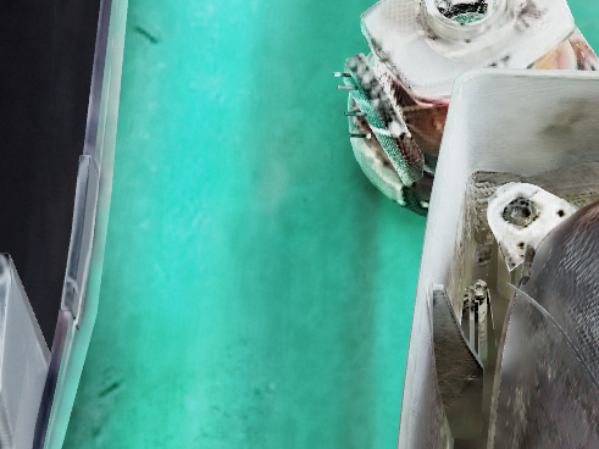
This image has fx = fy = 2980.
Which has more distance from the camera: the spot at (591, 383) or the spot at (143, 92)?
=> The spot at (143, 92)
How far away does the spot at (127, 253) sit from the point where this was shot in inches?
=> 43.3 inches
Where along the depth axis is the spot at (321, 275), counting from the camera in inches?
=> 43.0 inches
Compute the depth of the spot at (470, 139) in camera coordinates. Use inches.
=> 39.6 inches
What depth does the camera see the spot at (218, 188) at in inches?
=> 43.9 inches
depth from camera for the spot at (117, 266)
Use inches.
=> 43.2 inches
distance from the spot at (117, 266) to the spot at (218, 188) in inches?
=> 2.0 inches
